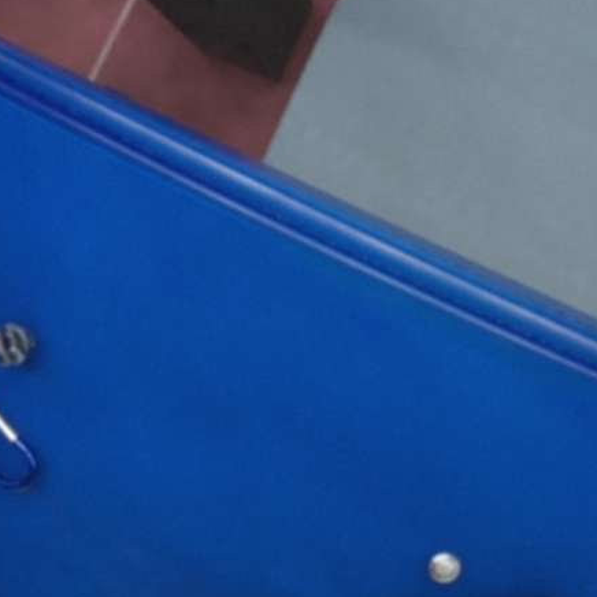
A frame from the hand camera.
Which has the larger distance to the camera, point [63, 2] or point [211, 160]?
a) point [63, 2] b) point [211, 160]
a
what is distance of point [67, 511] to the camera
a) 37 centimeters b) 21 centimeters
b
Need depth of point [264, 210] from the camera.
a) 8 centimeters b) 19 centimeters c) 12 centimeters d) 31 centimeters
b
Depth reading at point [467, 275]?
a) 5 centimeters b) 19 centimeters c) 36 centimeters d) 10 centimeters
b
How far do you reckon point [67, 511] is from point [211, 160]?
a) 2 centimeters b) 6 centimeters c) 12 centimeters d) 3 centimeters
c
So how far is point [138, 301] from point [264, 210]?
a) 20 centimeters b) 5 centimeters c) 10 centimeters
b
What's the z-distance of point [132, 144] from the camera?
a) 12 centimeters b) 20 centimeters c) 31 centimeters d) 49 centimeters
b
